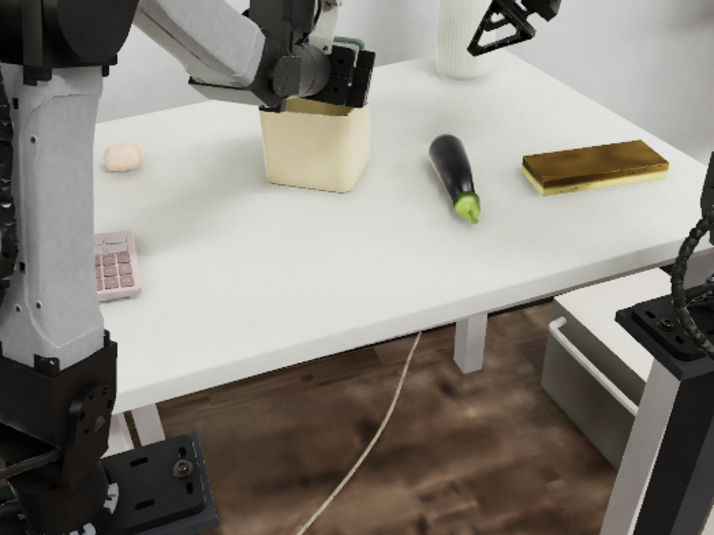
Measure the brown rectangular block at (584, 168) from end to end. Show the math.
Physical span: about 16.4 cm
Opposite edges: (525, 177), (663, 157)
Span in the image = sqrt((663 - 525)^2 + (177 - 157)^2) = 139 px
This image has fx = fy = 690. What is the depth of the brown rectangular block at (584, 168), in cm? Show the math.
Distance = focal length * physical span / span in the image = 690 * 16.4 / 139 = 81.4 cm
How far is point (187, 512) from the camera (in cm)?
51.8
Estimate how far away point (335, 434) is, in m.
1.510
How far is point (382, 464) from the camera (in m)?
1.435
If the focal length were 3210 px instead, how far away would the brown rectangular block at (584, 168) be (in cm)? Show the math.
Distance = focal length * physical span / span in the image = 3210 * 16.4 / 139 = 378.7 cm
